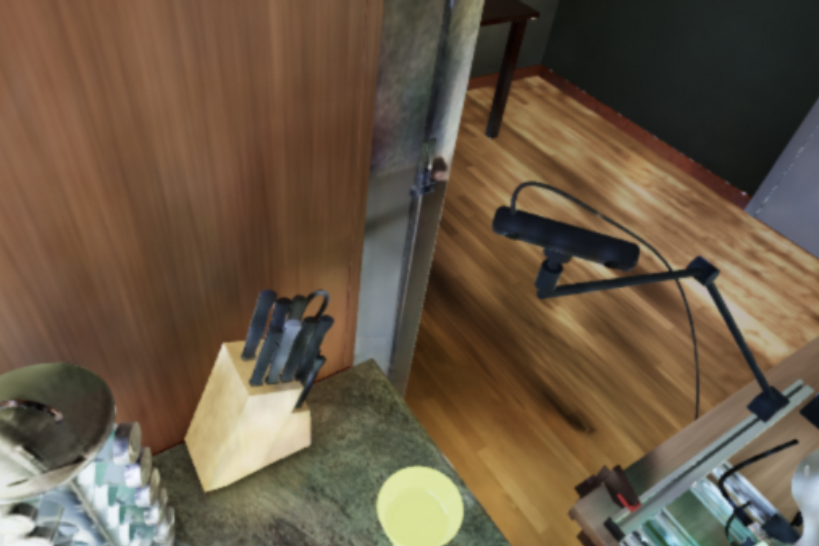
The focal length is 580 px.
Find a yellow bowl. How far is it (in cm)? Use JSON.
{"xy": [404, 498], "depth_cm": 84.9}
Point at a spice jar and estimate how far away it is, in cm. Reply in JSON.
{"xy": [16, 514], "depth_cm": 55.6}
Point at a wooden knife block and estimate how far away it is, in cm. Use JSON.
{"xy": [220, 427], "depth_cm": 84.9}
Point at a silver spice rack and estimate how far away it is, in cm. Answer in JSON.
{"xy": [62, 424], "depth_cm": 60.0}
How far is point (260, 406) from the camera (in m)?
0.816
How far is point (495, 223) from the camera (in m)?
0.685
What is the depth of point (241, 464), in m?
0.896
